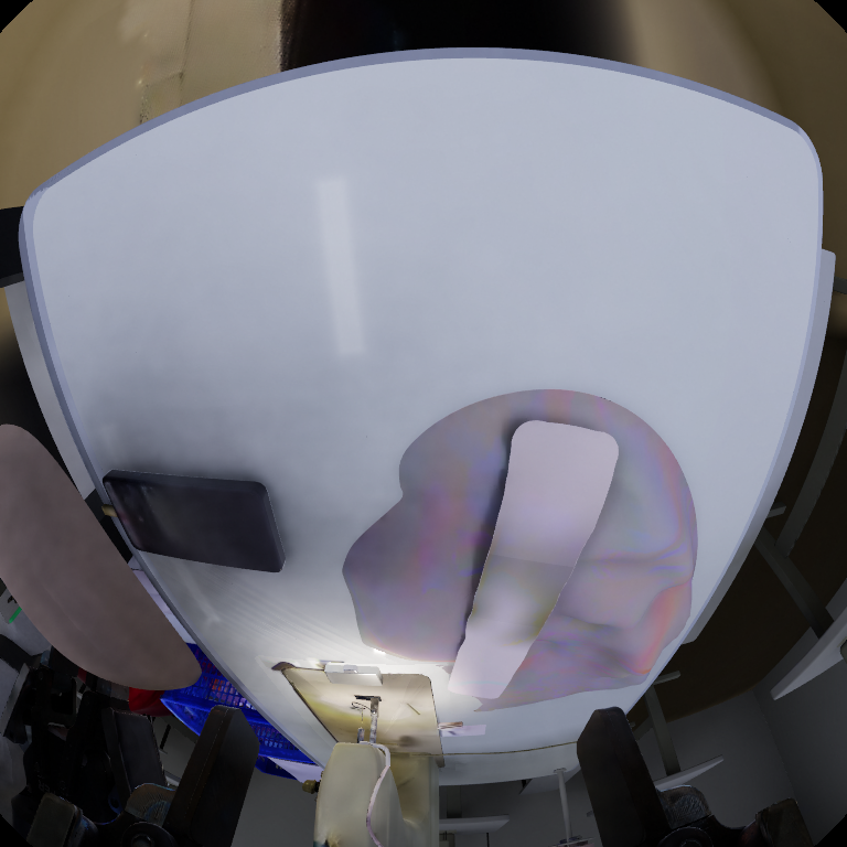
the surface at x=638, y=195 position wrt fingertips:
113 millimetres to the right, 164 millimetres up and 125 millimetres forward
fingertip plane to the pale fabric strip @ x=521, y=601:
138 millimetres
fingertips → the brownish-pink rounded slab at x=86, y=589:
146 millimetres
remaining TCP advance to the surface at x=570, y=414:
140 millimetres
sideways move to the pale fabric strip @ x=521, y=601:
67 millimetres to the right
L/R of the surface at x=570, y=414 w.r.t. gripper:
Right
